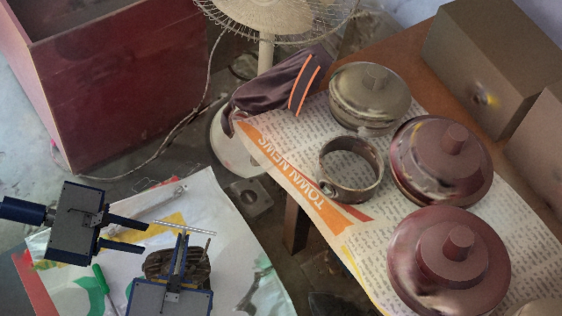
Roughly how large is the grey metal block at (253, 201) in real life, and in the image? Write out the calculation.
Real span ≈ 12.8 cm
Endpoints: (239, 180), (264, 216)
Apparent span = √((264 − 239)² + (216 − 180)²) = 44 px
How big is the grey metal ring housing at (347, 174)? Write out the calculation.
Real span ≈ 13.4 cm
Endpoints: (338, 202), (359, 137)
Apparent span = √((359 − 338)² + (202 − 137)²) = 68 px
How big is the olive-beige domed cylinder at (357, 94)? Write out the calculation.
Real span ≈ 16.5 cm
Endpoints: (329, 80), (403, 117)
Apparent span = √((403 − 329)² + (117 − 80)²) = 83 px
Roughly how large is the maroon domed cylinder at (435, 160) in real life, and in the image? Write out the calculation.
Real span ≈ 20.0 cm
Endpoints: (389, 159), (492, 163)
Apparent span = √((492 − 389)² + (163 − 159)²) = 103 px
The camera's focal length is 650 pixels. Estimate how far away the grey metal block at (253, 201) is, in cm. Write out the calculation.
Depth = focal length × real span ÷ apparent span = 650 × 12.8 ÷ 44 = 189.1 cm
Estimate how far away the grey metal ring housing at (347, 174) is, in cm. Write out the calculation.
Depth = focal length × real span ÷ apparent span = 650 × 13.4 ÷ 68 = 128.1 cm
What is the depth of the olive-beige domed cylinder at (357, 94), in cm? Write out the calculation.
Depth = focal length × real span ÷ apparent span = 650 × 16.5 ÷ 83 = 129.2 cm
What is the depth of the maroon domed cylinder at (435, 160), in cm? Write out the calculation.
Depth = focal length × real span ÷ apparent span = 650 × 20.0 ÷ 103 = 126.2 cm
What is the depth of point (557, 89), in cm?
116.0
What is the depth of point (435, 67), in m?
1.427
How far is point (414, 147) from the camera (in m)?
1.212
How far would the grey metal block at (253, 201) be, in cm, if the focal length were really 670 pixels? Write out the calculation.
Depth = focal length × real span ÷ apparent span = 670 × 12.8 ÷ 44 = 194.9 cm
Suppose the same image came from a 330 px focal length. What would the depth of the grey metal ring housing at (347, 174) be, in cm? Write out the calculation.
Depth = focal length × real span ÷ apparent span = 330 × 13.4 ÷ 68 = 65.0 cm
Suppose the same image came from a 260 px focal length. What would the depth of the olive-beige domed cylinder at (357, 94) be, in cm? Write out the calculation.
Depth = focal length × real span ÷ apparent span = 260 × 16.5 ÷ 83 = 51.7 cm
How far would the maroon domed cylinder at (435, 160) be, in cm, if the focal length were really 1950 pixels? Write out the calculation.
Depth = focal length × real span ÷ apparent span = 1950 × 20.0 ÷ 103 = 378.6 cm
